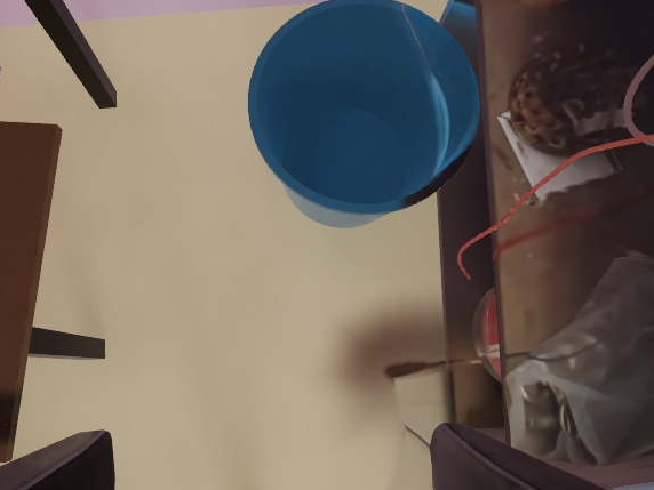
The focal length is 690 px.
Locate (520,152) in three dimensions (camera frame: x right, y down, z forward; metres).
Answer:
(0.216, -0.105, 0.799)

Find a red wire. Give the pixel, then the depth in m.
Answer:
[620, 143], 0.446 m

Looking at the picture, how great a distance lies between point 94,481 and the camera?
3.55 inches

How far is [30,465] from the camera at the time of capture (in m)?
0.08

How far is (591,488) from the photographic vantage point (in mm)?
73

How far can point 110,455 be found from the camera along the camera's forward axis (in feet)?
0.33

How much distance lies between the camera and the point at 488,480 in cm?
8.0

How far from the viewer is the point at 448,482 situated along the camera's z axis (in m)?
0.10

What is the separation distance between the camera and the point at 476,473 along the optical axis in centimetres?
8.5

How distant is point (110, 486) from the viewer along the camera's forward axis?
0.329 feet

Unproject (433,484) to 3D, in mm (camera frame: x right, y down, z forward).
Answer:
(16, 36, 108)
